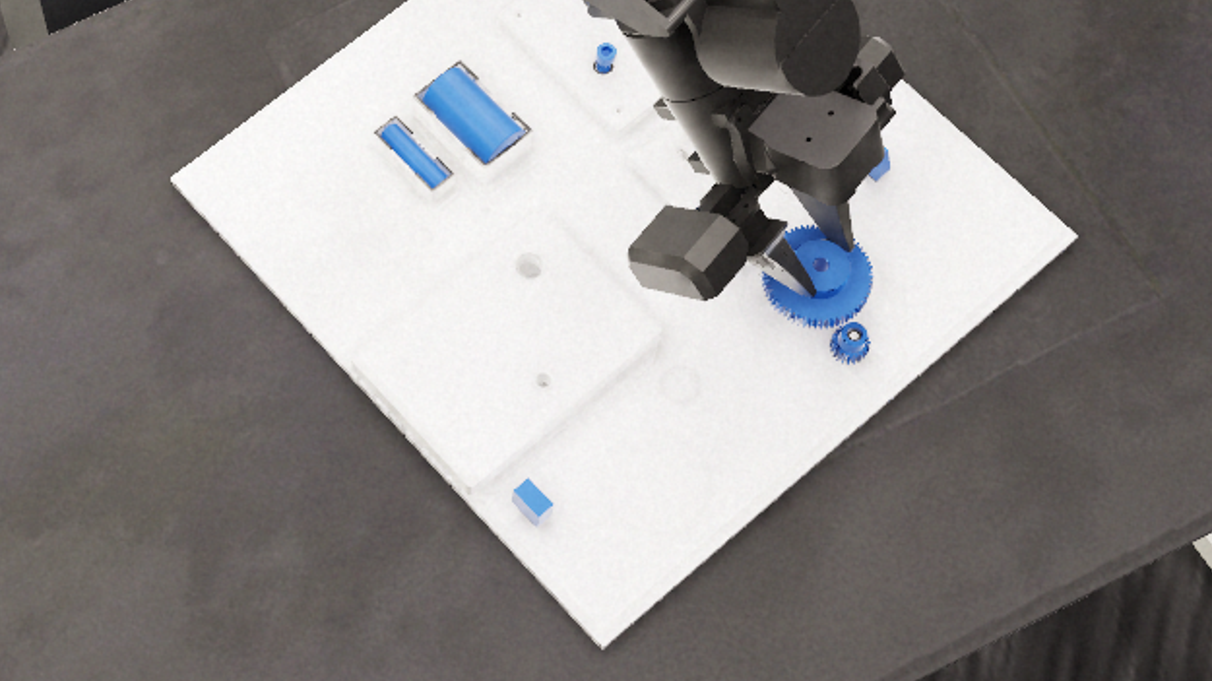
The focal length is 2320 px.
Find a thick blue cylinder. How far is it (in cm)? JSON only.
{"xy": [466, 115], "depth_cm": 139.6}
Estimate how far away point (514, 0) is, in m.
1.456
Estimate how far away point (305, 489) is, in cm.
133.4
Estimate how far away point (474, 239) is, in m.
1.393
